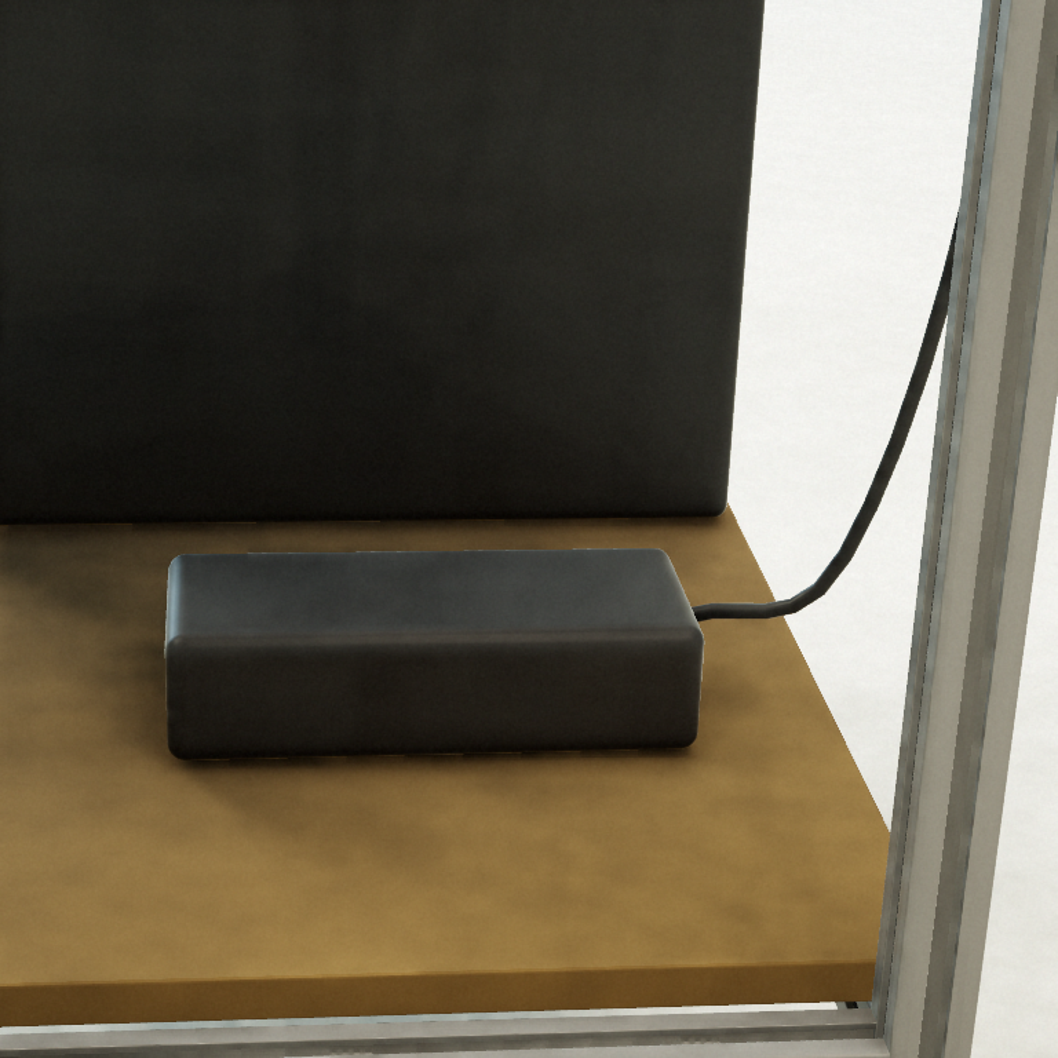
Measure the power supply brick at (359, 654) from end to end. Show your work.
Physical size ≈ 13.9 cm
Opposite edges: (165, 657), (703, 650)
Size in pixels = √((703 - 165)² + (657 - 650)²) = 538 px
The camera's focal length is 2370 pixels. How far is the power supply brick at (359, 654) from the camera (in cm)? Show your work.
Distance = focal length × physical size / size in pixels = 2370 × 13.9 / 538 = 61.2 cm
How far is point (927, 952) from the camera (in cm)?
51.9
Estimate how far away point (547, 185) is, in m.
0.73
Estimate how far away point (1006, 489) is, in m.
0.48
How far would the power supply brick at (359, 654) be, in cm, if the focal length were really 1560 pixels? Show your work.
Distance = focal length × physical size / size in pixels = 1560 × 13.9 / 538 = 40.3 cm
